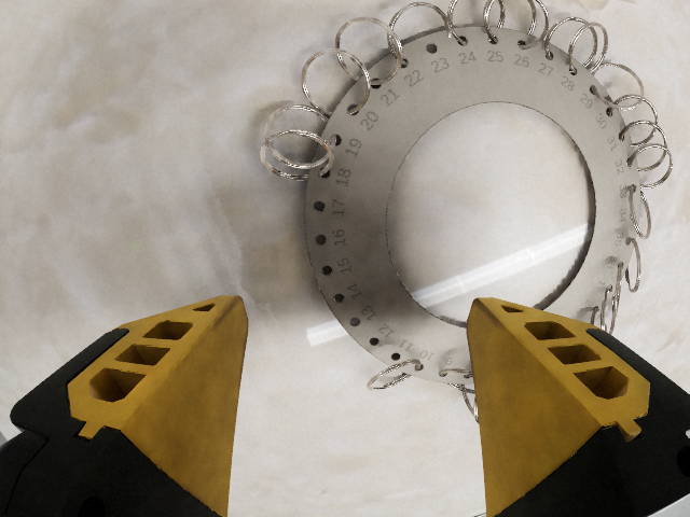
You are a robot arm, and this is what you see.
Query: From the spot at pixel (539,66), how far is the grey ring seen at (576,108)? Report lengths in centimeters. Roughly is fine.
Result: 2 cm
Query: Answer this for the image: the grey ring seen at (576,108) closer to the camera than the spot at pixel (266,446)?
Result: yes
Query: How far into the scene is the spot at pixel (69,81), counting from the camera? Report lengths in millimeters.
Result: 102 mm
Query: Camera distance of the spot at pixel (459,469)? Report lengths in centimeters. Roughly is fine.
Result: 16 cm
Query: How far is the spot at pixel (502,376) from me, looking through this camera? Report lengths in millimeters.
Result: 74 mm
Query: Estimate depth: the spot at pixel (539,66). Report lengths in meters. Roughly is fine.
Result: 0.10 m
